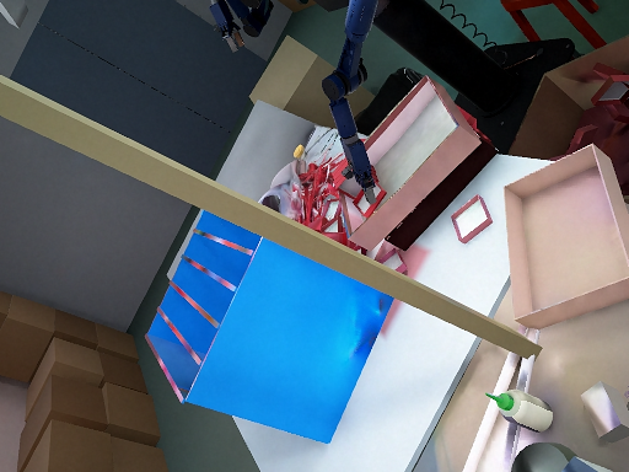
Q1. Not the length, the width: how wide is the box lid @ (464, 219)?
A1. 0.1 metres.

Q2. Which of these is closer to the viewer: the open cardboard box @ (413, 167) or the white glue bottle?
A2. The white glue bottle.

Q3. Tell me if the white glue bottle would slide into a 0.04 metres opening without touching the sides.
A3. No.

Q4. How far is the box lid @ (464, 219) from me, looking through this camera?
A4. 1.4 metres.

